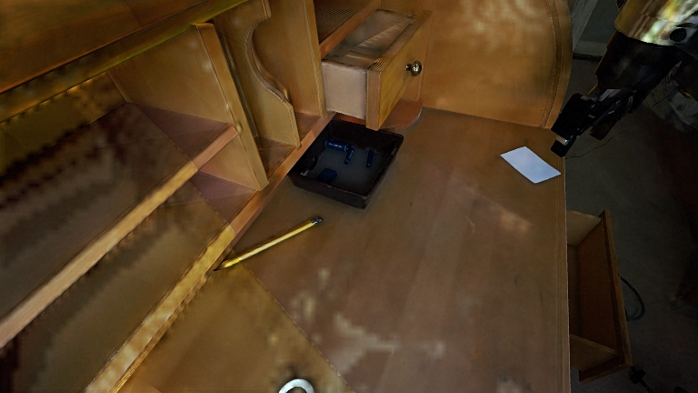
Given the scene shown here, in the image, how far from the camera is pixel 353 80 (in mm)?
365

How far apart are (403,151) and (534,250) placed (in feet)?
0.928

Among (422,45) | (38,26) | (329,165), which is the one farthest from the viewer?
(329,165)

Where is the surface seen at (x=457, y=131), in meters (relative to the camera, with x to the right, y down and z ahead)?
(0.229, -0.137, 0.628)

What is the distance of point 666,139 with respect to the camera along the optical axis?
62.11 inches

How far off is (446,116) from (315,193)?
354 mm

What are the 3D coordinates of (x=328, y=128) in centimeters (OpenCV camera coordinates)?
(-4.1, -13.7, 60.4)

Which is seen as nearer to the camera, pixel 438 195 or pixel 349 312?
pixel 349 312

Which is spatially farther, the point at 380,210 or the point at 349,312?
the point at 380,210

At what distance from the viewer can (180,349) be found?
14.51 inches

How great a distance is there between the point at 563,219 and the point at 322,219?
382mm

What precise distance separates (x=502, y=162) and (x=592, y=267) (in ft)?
1.245

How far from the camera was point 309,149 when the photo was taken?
1.818 feet

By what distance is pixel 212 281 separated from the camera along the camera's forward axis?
42.8 centimetres

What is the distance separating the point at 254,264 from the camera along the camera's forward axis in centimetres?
44.3

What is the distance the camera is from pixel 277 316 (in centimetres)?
39.0

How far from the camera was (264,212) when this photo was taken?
1.668ft
